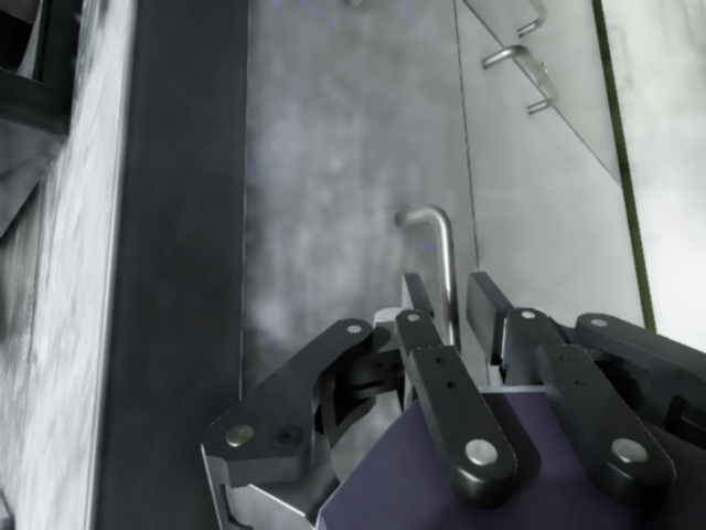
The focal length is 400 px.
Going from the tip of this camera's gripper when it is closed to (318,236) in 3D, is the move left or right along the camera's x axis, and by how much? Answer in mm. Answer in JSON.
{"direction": "left", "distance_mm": 51}

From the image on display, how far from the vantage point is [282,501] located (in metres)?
0.074

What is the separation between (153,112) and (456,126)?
0.662ft

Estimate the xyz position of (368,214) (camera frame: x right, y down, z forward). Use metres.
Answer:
(0.007, -0.023, 0.183)

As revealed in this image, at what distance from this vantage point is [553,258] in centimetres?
36.7

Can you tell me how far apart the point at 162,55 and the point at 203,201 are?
0.138 feet

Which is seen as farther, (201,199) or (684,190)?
(684,190)

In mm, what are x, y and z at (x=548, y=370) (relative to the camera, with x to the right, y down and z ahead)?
(45, 24, 92)

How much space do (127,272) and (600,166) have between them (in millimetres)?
671

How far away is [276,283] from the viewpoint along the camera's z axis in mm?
141

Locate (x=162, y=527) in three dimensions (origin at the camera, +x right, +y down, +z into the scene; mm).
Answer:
(-45, 62, 94)

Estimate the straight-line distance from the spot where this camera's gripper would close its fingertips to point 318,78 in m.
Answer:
0.107

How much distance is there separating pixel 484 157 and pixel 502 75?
10.5 cm

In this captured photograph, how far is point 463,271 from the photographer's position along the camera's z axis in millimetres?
239

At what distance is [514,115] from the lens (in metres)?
0.349

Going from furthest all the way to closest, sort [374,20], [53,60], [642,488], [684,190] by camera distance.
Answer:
[684,190] → [374,20] → [53,60] → [642,488]

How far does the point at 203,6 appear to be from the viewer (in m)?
0.124

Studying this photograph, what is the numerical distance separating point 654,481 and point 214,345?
99mm

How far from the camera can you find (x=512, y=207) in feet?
1.025

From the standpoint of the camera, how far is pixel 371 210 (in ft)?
0.606

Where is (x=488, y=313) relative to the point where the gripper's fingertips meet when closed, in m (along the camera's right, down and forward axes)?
(0.010, 0.004, -0.030)

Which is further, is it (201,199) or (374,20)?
(374,20)

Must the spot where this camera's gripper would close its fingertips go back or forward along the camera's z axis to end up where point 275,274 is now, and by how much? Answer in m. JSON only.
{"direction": "back", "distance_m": 0.029}

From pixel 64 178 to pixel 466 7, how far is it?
299 millimetres

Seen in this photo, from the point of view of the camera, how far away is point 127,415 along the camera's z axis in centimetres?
9.3

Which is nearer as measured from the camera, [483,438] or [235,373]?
[483,438]

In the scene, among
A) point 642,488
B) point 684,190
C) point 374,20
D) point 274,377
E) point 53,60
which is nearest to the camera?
point 642,488
